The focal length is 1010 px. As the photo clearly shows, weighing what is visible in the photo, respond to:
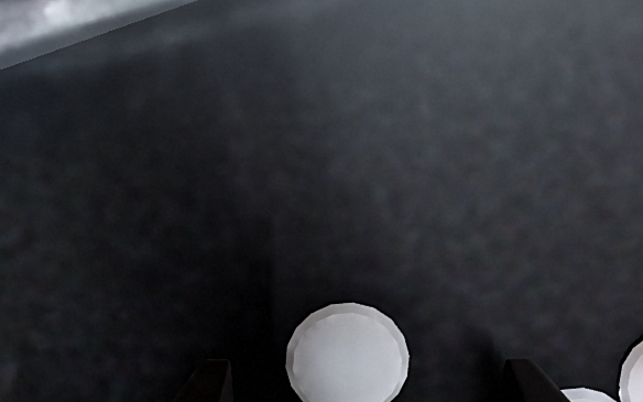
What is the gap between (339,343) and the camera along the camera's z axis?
13.0 cm

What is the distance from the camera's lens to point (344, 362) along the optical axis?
0.428ft

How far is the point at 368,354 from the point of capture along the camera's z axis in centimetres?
13.0

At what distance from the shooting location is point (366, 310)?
12.9 cm

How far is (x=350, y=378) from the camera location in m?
0.131

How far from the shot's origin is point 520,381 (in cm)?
10.7

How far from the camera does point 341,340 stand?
0.425ft

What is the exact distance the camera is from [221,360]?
113mm
